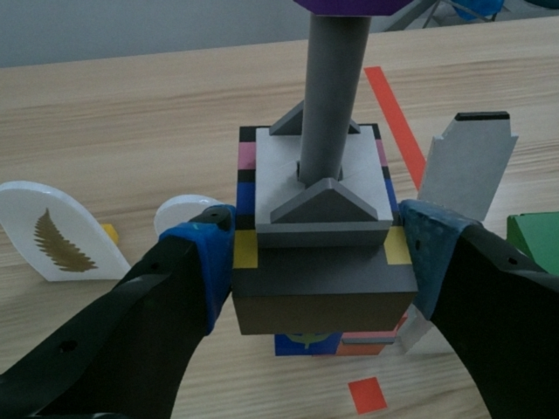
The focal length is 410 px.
State whether the white plaque located at (x=70, y=239) appears left or right of the gripper.
=> left
Is the white container located at (x=452, y=163) within a radius of 0.1 metres around the gripper fingertips? Yes or no?
=> no
How far forward must the end effector still travel before its fingertips come level with the white plaque located at (x=70, y=239), in m? Leave out the unit.
=> 0.104
